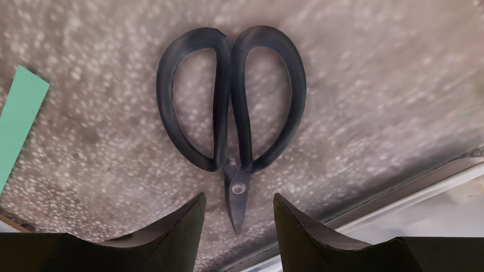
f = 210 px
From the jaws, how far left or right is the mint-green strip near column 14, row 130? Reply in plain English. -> For the mint-green strip near column 14, row 130: 14.1 cm to the left.
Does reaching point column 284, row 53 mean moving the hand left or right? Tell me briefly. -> Going by the photo, right.
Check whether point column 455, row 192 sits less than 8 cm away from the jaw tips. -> nope
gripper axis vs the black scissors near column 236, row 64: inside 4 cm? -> nope
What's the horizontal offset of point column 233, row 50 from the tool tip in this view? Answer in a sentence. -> It comes to 0.1 cm to the left.
